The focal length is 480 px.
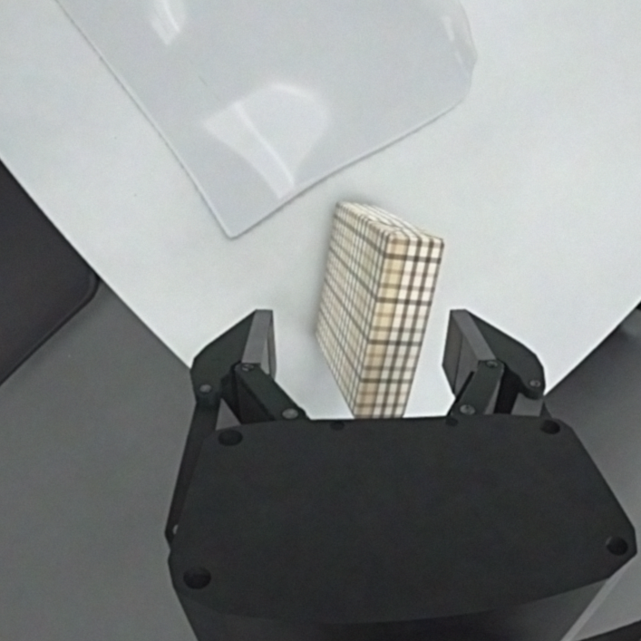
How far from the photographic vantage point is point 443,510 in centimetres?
7.7

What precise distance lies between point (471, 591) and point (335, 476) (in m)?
0.033

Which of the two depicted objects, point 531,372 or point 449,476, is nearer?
point 449,476

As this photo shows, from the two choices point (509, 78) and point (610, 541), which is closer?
point (610, 541)

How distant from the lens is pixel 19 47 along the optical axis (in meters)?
0.221

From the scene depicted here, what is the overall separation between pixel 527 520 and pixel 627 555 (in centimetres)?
2.0

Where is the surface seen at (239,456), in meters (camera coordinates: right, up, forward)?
(-0.016, -0.027, 0.090)

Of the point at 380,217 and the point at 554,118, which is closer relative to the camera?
the point at 380,217

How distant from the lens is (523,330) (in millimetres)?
383

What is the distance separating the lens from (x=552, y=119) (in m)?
0.314

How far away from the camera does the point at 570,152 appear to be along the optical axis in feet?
1.077

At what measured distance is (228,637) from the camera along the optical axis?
0.064 m

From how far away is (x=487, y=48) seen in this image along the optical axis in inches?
11.14

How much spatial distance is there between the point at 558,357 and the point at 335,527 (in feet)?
1.302

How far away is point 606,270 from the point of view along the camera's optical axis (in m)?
0.381

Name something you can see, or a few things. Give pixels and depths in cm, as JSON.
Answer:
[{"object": "beige plaid box", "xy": [354, 301], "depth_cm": 25.7}, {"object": "translucent plastic packaging", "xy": [267, 104], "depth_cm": 26.7}]

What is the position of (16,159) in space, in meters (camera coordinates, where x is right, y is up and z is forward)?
(-0.195, 0.098, 0.248)

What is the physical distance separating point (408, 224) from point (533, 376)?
0.134 meters
